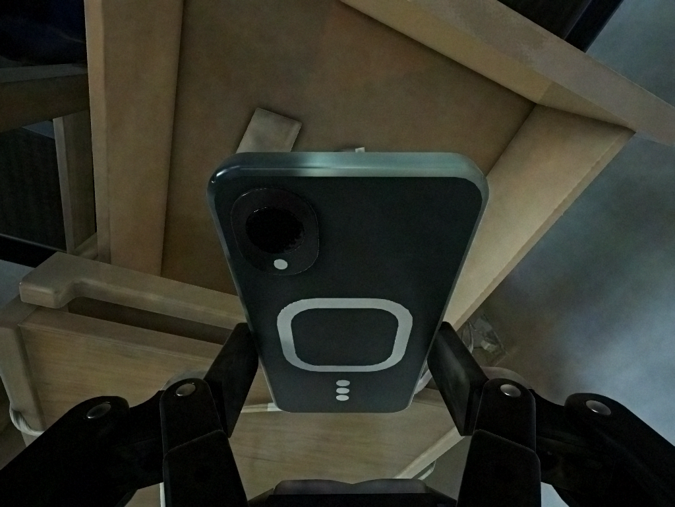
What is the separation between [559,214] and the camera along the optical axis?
25.1 cm

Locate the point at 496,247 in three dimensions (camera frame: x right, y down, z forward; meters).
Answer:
(0.158, -0.006, 0.297)

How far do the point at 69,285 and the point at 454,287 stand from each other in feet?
0.847

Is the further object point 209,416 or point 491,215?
point 491,215

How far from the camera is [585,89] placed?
18.5cm

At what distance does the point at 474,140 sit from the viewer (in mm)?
322

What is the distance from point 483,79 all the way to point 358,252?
0.296m

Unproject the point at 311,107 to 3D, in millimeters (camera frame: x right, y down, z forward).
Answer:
(-26, -146, 299)

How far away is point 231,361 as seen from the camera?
9.5cm

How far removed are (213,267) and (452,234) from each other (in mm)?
380

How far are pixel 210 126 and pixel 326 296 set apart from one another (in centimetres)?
28.0

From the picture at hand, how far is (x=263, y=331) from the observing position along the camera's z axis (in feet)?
0.374

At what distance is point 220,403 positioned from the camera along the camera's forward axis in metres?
0.089

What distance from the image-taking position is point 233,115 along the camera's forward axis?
0.300 meters

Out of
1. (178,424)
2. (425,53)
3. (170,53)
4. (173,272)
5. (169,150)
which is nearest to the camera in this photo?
(178,424)

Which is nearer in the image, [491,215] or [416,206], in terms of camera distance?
[416,206]

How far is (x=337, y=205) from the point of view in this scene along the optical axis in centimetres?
7.7
